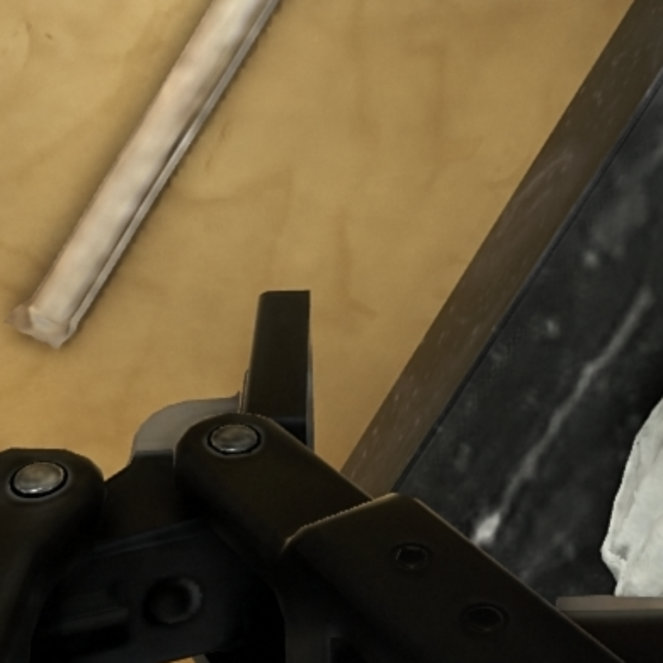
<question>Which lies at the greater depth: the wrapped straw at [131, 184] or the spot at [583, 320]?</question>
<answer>That's the wrapped straw at [131, 184].</answer>
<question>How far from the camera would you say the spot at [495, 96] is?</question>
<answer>Its depth is about 379 millimetres.</answer>
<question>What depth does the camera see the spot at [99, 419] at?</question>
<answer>Close to 428 millimetres.</answer>
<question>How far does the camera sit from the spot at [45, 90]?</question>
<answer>Roughly 374 millimetres from the viewpoint.</answer>
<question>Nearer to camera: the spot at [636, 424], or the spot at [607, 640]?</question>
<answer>Pretty sure it's the spot at [607, 640].</answer>
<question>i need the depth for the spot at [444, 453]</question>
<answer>It's roughly 259 millimetres from the lens.</answer>
